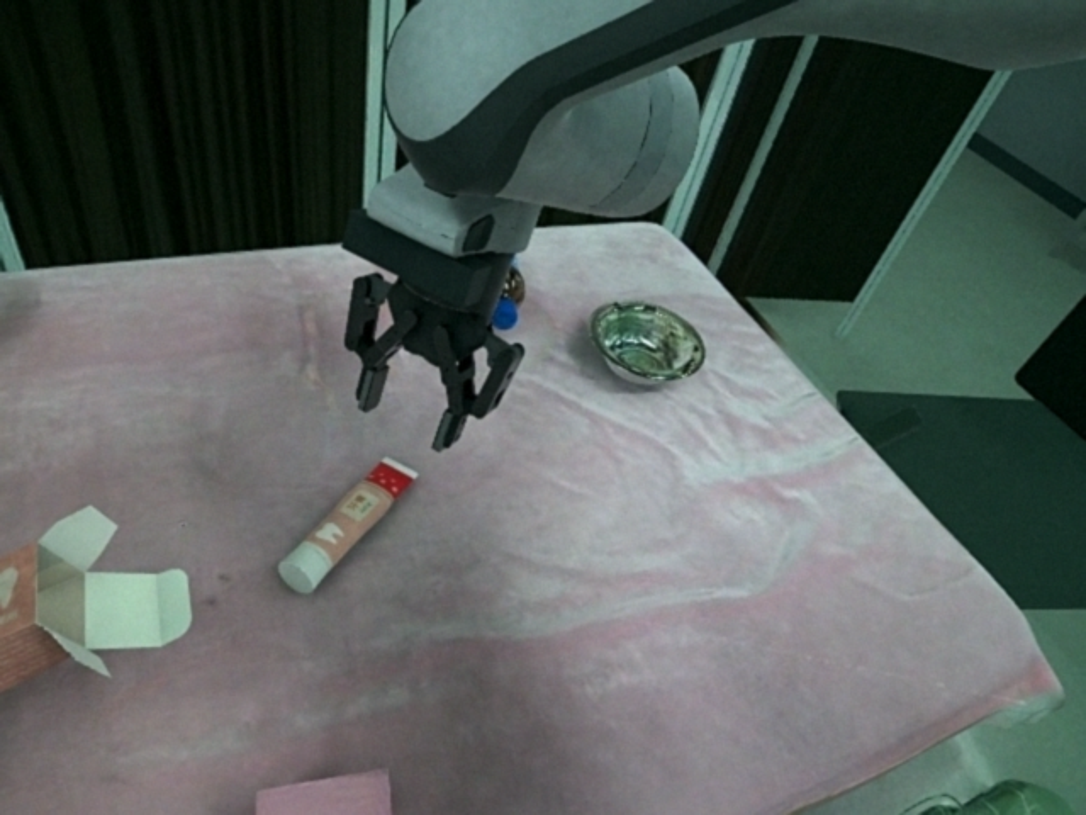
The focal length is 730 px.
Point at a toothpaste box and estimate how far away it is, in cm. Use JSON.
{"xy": [75, 617], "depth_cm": 37.1}
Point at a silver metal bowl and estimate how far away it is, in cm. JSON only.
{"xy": [637, 325], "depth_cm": 84.4}
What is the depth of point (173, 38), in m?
0.987
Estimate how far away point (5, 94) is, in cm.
98.7
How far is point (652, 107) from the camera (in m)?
0.377
